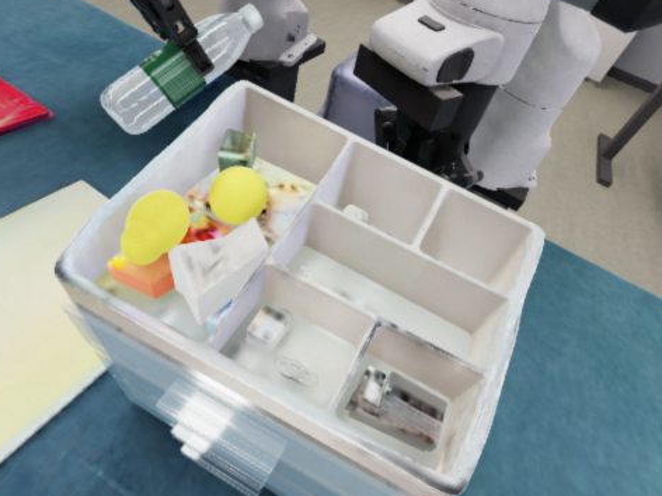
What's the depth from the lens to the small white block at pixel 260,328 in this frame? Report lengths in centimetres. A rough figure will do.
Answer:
20 cm
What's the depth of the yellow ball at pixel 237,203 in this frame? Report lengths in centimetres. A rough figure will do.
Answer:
21 cm
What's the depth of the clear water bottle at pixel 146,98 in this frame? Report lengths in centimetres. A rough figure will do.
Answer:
48 cm
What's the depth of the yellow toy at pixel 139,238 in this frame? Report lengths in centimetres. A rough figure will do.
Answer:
19 cm
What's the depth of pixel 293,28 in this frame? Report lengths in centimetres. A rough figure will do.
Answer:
77 cm
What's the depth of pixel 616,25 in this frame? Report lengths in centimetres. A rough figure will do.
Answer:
32 cm
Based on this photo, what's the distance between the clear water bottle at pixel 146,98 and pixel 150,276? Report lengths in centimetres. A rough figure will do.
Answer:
36 cm
